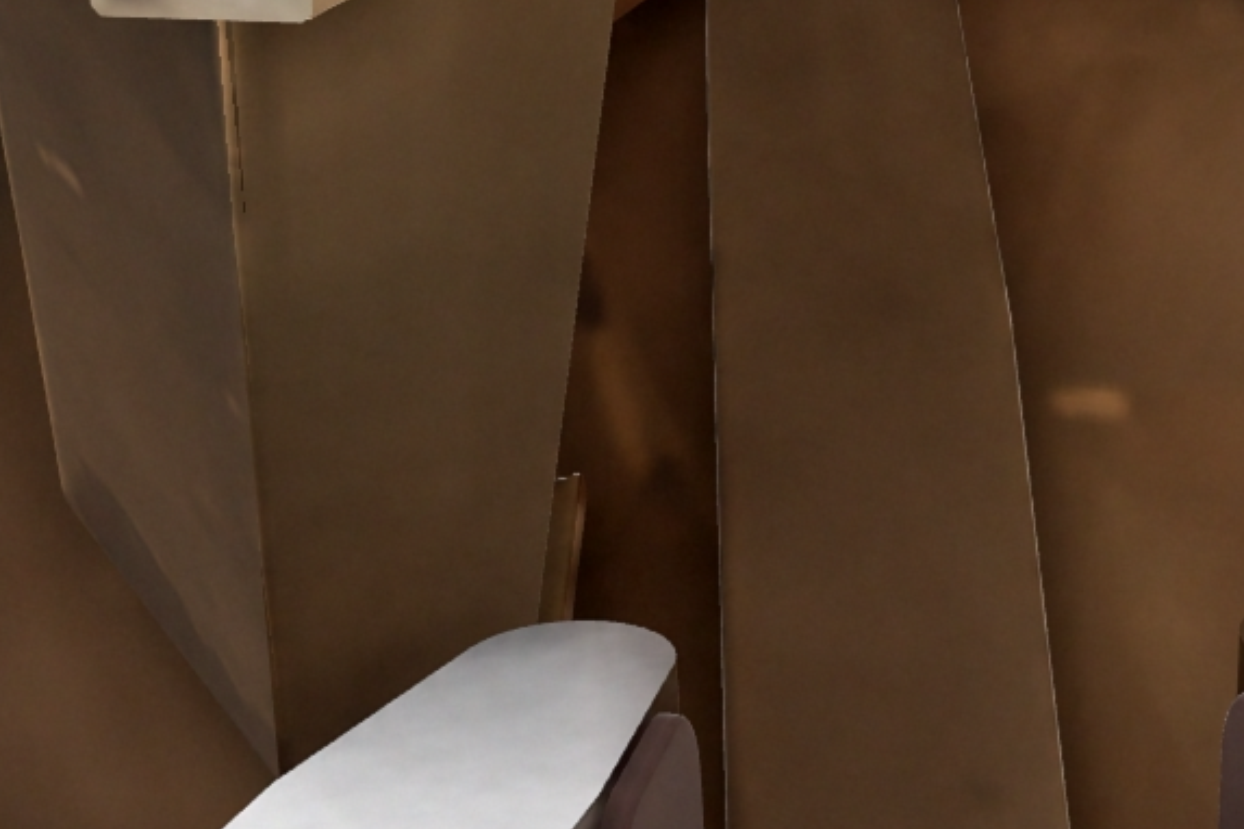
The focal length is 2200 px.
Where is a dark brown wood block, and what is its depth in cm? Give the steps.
Pixel: (865, 821)
Edges: (721, 616), (1044, 608)
Apparent size = √((1044 - 721)² + (616 - 608)²) = 323 px
Physical size ≈ 3.7 cm
Depth = focal length × physical size / apparent size = 2200 × 3.7 / 323 = 25.2 cm
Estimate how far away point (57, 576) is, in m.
0.262
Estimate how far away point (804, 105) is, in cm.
27.9
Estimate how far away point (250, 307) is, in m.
0.177
